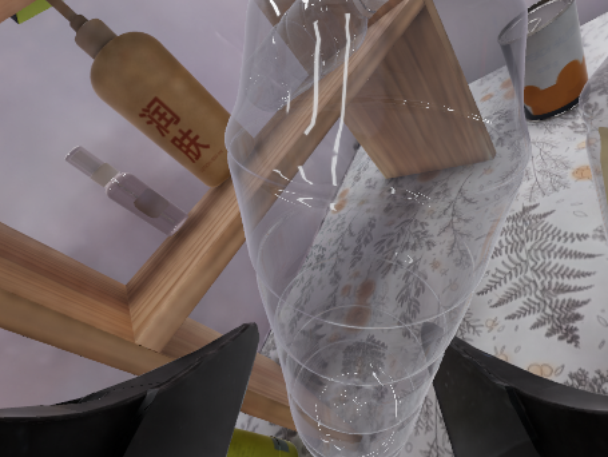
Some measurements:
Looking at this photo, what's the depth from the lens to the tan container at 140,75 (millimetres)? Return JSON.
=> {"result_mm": 284}
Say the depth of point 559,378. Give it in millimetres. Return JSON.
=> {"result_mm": 168}
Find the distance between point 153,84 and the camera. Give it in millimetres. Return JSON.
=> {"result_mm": 288}
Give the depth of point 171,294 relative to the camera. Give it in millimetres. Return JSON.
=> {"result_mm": 179}
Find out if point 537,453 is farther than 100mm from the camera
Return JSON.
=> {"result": false}
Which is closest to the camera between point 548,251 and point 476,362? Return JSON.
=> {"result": "point 476,362"}
